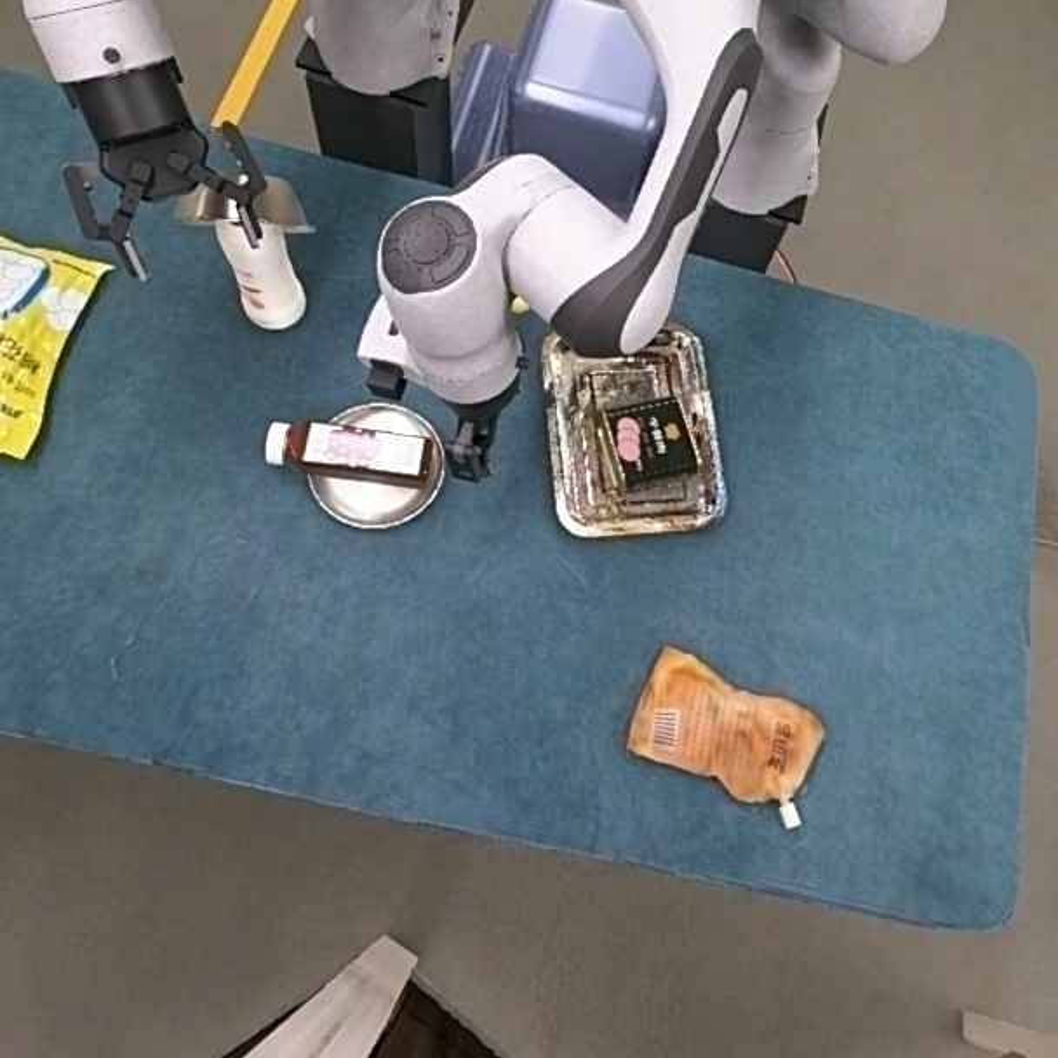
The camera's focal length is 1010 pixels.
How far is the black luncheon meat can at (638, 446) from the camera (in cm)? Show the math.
Real size ≈ 10.5 cm
Edge pixels: (604, 454), (692, 434)
Size in pixels = √((692 - 604)² + (454 - 434)²) = 90 px
Distance from the camera = focal length × real size / size in pixels = 1010 × 10.5 / 90 = 117.8 cm
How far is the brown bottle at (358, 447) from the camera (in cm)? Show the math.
Real size ≈ 5.7 cm
Edge pixels: (353, 481), (361, 428)
Size in pixels = √((361 - 353)² + (481 - 428)²) = 54 px
Distance from the camera = focal length × real size / size in pixels = 1010 × 5.7 / 54 = 106.6 cm
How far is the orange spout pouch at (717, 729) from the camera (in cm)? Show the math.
Real size ≈ 18.6 cm
Edge pixels: (642, 694), (806, 770)
Size in pixels = √((806 - 642)² + (770 - 694)²) = 181 px
Distance from the camera = focal length × real size / size in pixels = 1010 × 18.6 / 181 = 103.8 cm
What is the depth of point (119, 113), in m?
0.772
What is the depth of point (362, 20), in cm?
117.9
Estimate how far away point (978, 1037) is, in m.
1.601
